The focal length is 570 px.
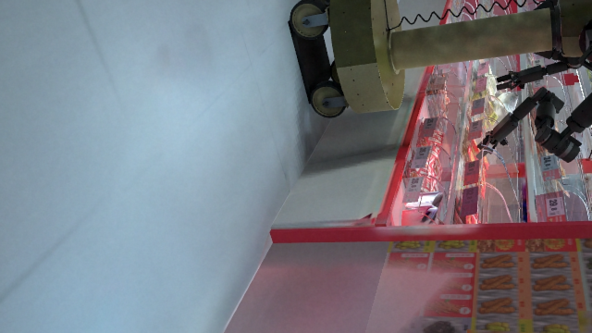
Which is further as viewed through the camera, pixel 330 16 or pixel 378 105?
pixel 378 105

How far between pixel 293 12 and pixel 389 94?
50.0 centimetres

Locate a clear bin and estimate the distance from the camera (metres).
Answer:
(487, 168), 2.230 metres

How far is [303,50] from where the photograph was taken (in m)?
2.364

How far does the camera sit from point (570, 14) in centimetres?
200.7

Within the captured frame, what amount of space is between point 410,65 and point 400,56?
0.182ft

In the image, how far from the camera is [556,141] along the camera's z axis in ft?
6.307

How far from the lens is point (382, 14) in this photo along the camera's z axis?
2255 mm

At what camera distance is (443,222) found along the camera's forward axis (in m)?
2.051

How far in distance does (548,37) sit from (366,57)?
66.6cm

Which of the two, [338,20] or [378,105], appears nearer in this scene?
[338,20]

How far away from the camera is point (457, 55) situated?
2.227 meters

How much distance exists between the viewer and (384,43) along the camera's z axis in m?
2.253

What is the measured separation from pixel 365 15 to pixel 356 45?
114 millimetres

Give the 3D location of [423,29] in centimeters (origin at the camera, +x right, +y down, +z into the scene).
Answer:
(50.8, -54.8, 228.0)

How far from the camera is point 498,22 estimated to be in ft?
7.063

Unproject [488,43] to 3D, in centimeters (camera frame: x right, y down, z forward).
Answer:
(73.0, -46.8, 216.4)

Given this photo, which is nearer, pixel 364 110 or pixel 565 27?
pixel 565 27
